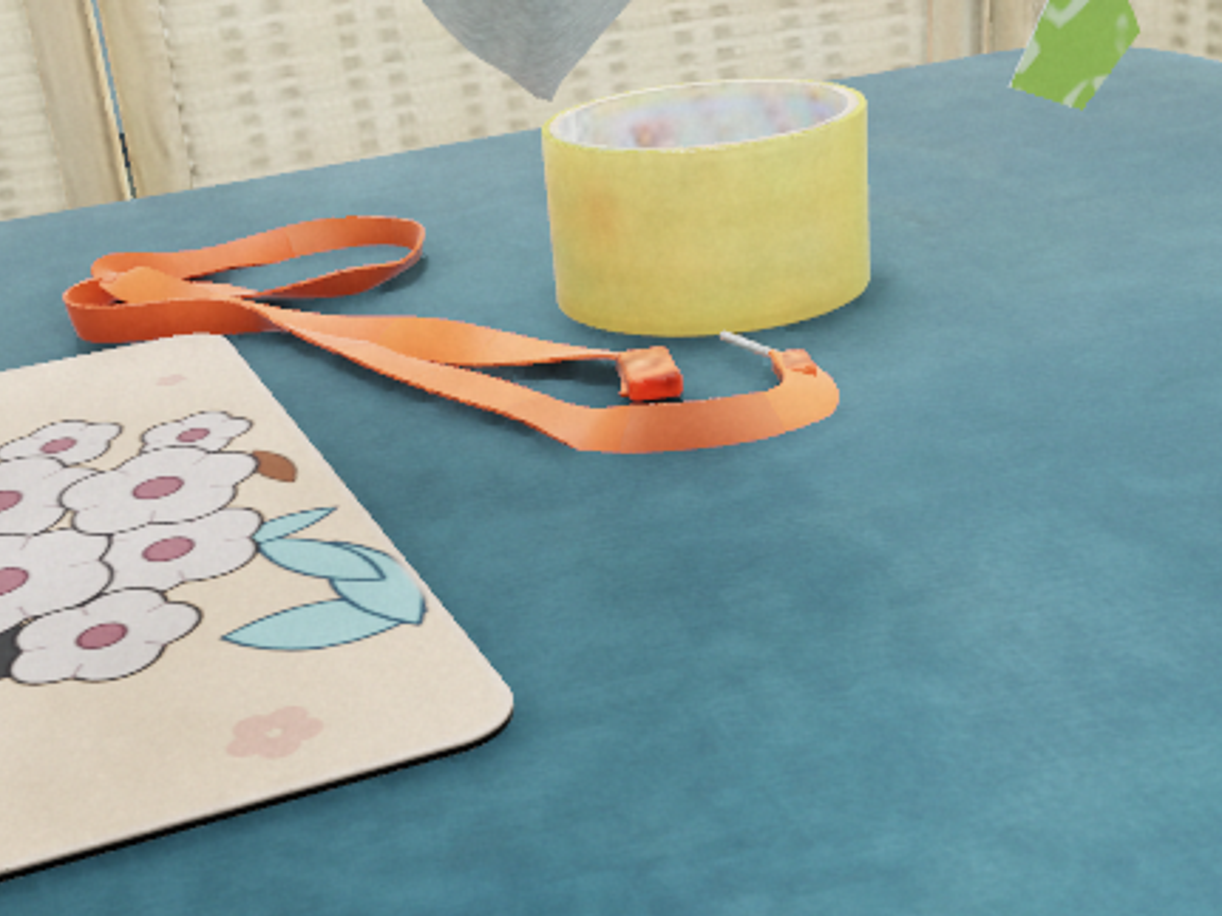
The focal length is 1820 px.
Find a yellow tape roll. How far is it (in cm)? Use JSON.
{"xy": [789, 222], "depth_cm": 48.0}
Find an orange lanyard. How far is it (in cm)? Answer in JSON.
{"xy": [633, 426], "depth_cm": 42.4}
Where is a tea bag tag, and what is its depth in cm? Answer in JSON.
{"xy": [1095, 29], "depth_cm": 34.3}
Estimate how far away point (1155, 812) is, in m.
0.27
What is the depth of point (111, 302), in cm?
58.7
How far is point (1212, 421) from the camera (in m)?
0.40
